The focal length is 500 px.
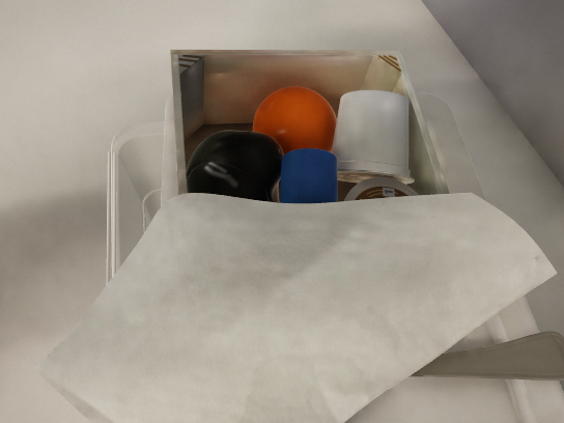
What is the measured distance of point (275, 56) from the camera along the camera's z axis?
0.910 feet

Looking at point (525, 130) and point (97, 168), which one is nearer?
point (97, 168)

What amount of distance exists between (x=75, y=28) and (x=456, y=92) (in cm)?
43.2

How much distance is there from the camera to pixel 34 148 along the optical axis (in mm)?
462

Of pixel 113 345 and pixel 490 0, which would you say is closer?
pixel 113 345

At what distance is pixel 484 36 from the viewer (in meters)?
0.553

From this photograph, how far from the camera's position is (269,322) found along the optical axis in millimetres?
205

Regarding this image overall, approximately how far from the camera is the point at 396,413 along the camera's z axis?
24.5cm

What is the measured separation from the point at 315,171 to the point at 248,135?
4.3 centimetres

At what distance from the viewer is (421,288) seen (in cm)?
21.2

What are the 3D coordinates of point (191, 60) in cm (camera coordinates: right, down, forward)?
(-4.8, -8.0, 26.6)

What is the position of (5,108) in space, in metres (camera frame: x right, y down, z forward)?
(-0.268, -0.100, 0.487)

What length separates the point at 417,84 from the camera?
55.8cm

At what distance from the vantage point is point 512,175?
1.619 feet

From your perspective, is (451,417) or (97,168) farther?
(97,168)

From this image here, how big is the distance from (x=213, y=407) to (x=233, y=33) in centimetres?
47.6

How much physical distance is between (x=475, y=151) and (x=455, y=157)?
19.5 cm
